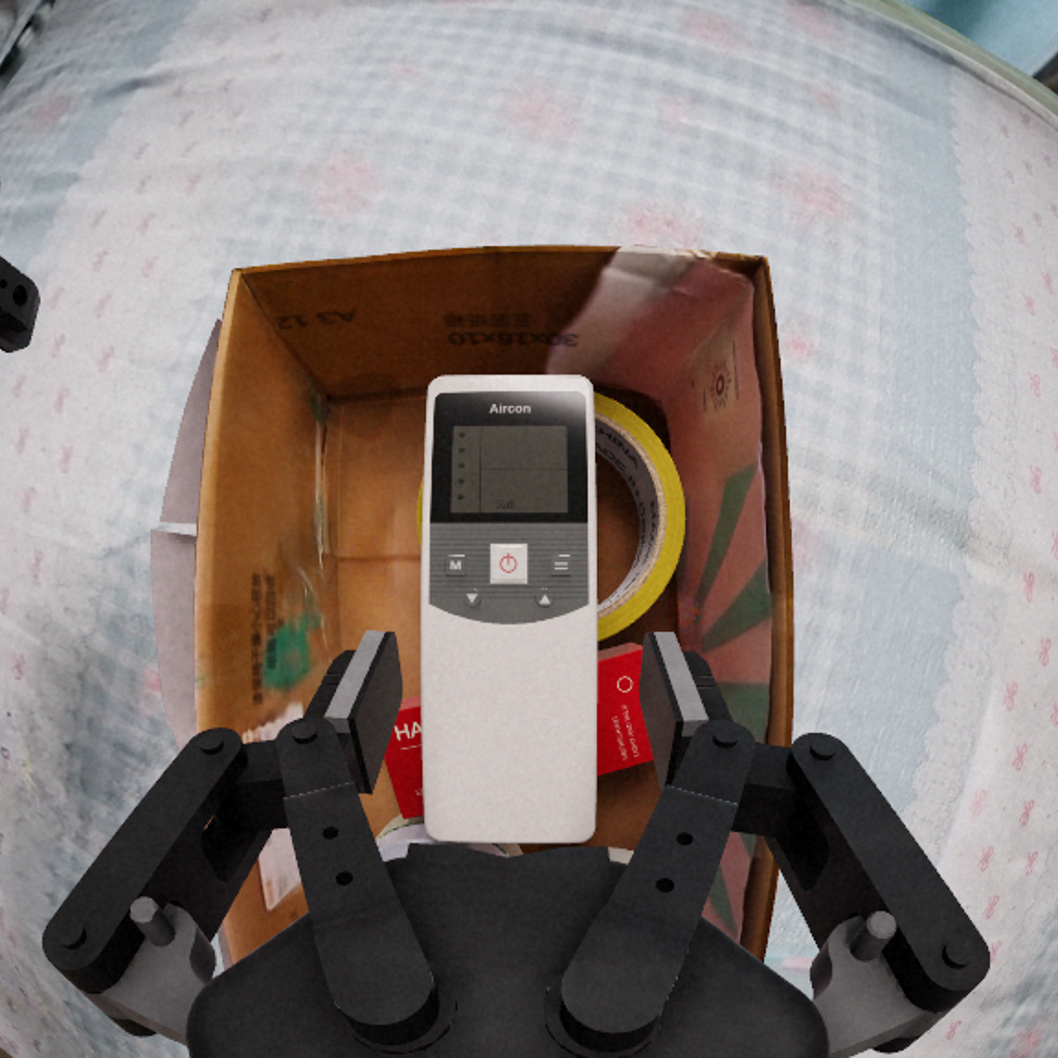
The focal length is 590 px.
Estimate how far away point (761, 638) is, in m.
0.156
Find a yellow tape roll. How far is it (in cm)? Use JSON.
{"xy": [665, 515], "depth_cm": 20.1}
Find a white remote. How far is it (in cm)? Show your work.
Location: (513, 539)
Opposite edges: (420, 608), (596, 608)
Size in the image = 596 - 420 = 176 px
True size ≈ 5.4 cm
Distance from the camera = focal length · true size / size in the image = 590 · 5.4 / 176 = 18.1 cm
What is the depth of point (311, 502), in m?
0.212
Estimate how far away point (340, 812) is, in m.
0.079
